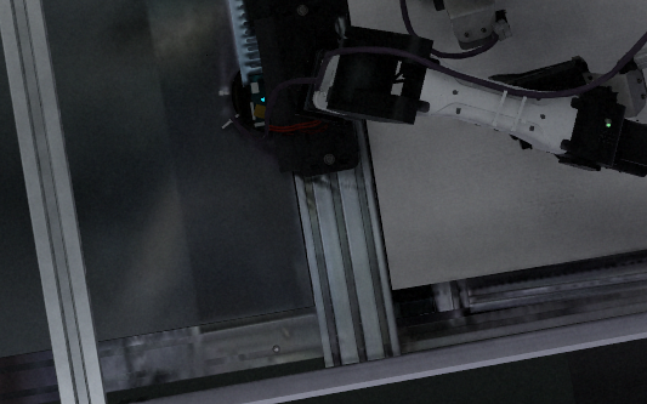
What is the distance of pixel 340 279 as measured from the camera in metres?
4.261

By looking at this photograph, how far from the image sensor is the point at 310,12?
4.252m

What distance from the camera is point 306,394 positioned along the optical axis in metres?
3.331

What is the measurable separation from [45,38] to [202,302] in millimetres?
1035

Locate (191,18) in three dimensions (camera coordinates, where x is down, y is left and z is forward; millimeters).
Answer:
(-212, 153, 4264)

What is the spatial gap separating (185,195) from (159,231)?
5.0 centimetres

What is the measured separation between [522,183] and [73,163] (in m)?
0.521

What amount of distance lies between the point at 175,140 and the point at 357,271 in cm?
26.0

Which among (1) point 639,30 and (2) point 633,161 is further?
(1) point 639,30

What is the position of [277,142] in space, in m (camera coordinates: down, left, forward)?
(-0.069, 0.053, 4.252)

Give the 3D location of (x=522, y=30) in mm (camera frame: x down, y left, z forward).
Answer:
(-199, -231, 4281)

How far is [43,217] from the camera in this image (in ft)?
10.669

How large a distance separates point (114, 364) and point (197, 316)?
0.110 m

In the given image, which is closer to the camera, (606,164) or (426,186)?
(606,164)

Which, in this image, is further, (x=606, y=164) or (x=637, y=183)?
(x=637, y=183)

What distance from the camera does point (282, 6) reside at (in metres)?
4.251

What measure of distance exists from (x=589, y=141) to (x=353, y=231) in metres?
0.463

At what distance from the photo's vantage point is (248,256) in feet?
13.966

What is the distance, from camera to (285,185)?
13.981 ft

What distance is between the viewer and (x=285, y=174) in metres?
4.262

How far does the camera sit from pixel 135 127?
13.967 feet
